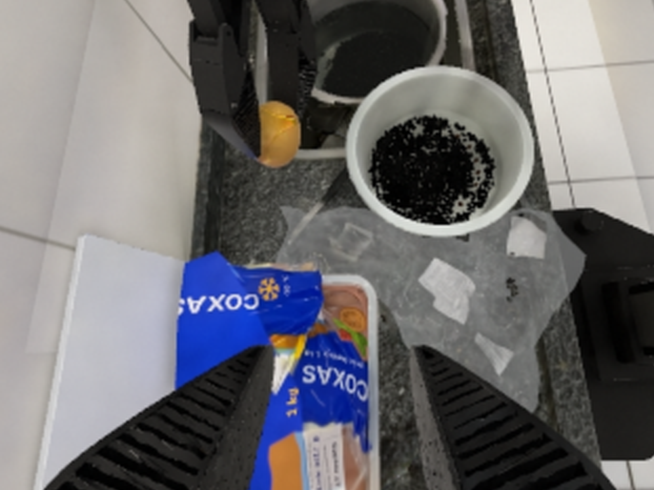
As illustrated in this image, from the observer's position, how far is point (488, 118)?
1.957 ft

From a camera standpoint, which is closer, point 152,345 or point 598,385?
point 152,345

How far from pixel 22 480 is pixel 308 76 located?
1.244 feet

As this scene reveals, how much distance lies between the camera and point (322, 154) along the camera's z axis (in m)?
0.681

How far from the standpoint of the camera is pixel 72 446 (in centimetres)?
39.9

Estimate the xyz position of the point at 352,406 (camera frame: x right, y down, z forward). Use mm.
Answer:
(34, 170, 479)

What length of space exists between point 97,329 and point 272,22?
12.76 inches

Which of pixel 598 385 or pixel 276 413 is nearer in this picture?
pixel 276 413

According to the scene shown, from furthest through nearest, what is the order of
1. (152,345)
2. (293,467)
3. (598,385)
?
(598,385) → (152,345) → (293,467)

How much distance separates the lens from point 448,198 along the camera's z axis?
2.010ft

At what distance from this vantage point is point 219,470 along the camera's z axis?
0.083 metres

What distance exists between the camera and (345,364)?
483mm

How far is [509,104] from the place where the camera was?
54.0 cm

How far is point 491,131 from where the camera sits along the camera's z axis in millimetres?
611

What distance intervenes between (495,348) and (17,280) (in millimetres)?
511

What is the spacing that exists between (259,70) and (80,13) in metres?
0.354

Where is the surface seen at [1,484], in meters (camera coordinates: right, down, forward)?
(-0.231, 0.168, 0.349)
